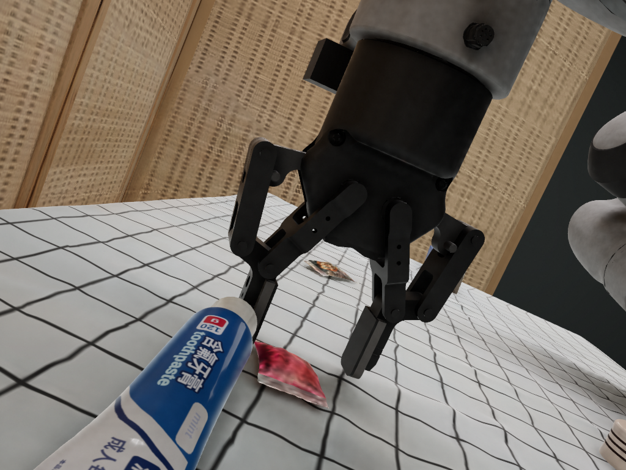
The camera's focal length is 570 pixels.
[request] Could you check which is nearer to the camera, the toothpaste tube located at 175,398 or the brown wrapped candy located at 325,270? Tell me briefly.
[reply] the toothpaste tube
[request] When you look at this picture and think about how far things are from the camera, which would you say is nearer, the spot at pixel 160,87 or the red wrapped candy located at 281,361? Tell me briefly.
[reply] That would be the red wrapped candy located at 281,361.
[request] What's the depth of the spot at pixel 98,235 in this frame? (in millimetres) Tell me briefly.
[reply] Estimated at 412 mm.
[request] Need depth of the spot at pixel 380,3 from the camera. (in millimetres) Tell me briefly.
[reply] The camera is 263 mm from the spot at pixel 380,3.
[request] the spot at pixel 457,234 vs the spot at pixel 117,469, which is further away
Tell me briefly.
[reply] That's the spot at pixel 457,234.
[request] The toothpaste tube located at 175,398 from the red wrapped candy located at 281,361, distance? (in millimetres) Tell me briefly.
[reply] About 109 mm.
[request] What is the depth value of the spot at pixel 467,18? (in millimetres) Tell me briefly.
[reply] 248 mm from the camera.
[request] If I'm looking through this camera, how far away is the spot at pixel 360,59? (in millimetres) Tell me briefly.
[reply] Close to 276 mm.
